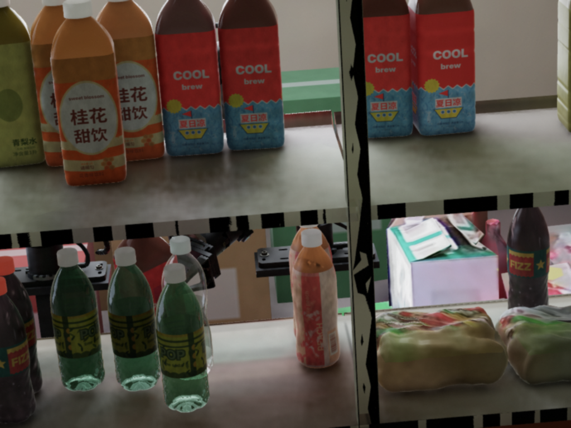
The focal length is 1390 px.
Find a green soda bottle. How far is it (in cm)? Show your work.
Position in the image: (125, 324)
Edges: (126, 266), (140, 390)
Size in pixels = √((140 − 126)² + (390 − 266)²) = 125 px
Physical size ≈ 18.7 cm
Depth = focal length × physical size / size in pixels = 1390 × 18.7 / 125 = 207.9 cm
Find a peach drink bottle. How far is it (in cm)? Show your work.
Position in the image: (316, 295)
Edges: (312, 247), (318, 368)
Size in pixels = √((318 − 312)² + (368 − 247)²) = 121 px
Physical size ≈ 18.4 cm
Depth = focal length × physical size / size in pixels = 1390 × 18.4 / 121 = 211.4 cm
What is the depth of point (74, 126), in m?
1.878
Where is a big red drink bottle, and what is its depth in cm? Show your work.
Position in the image: (245, 82)
Edges: (221, 76), (280, 72)
Size in pixels = √((280 − 221)² + (76 − 72)²) = 59 px
Physical size ≈ 8.5 cm
Depth = focal length × physical size / size in pixels = 1390 × 8.5 / 59 = 200.3 cm
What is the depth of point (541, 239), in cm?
209.6
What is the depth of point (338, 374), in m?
2.025
